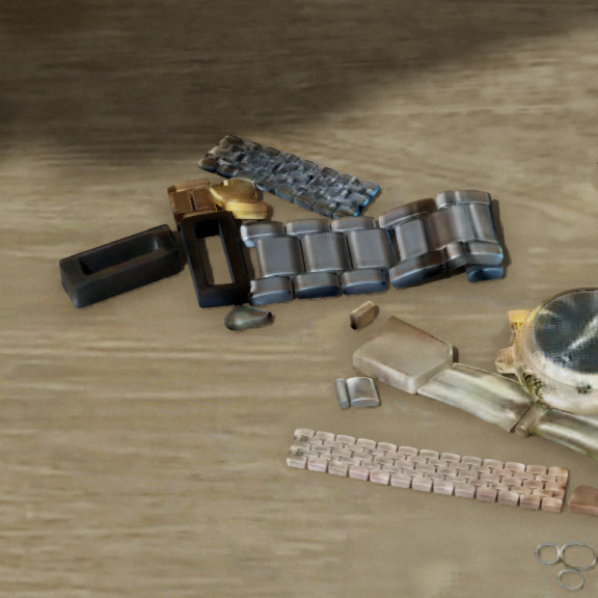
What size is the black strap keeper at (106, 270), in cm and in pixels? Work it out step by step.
Real size ≈ 2.6 cm
Edge pixels: (63, 286), (178, 245)
Apparent size = √((178 - 63)² + (286 - 245)²) = 122 px
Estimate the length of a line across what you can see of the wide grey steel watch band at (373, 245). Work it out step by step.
Real size ≈ 5.1 cm
Edge pixels: (257, 259), (496, 232)
Apparent size = √((496 - 257)² + (259 - 232)²) = 241 px
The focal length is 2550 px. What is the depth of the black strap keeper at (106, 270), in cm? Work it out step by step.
Distance from the camera = focal length · real size / apparent size = 2550 · 2.6 / 122 = 54.3 cm
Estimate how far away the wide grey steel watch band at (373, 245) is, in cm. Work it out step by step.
Distance from the camera = focal length · real size / apparent size = 2550 · 5.1 / 241 = 54.0 cm
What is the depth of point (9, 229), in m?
0.57
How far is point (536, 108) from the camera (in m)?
0.59
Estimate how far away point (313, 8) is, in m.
0.63
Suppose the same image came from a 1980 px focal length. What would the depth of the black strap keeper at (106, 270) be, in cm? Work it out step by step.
Distance from the camera = focal length · real size / apparent size = 1980 · 2.6 / 122 = 42.2 cm
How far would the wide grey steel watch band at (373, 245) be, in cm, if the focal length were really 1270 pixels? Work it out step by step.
Distance from the camera = focal length · real size / apparent size = 1270 · 5.1 / 241 = 26.9 cm
